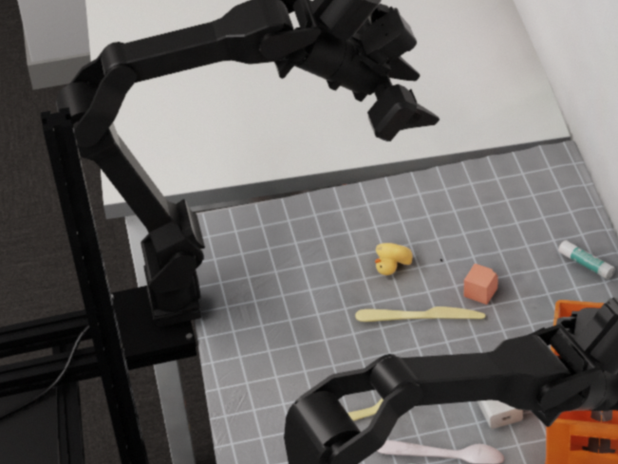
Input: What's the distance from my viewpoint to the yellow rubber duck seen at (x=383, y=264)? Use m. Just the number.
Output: 2.4
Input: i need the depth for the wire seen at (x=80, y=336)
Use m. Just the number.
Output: 2.4
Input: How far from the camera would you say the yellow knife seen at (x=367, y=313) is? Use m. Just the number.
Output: 2.4
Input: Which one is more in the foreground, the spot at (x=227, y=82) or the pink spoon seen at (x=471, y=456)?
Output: pink spoon seen at (x=471, y=456)
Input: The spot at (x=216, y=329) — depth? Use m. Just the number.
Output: 2.4
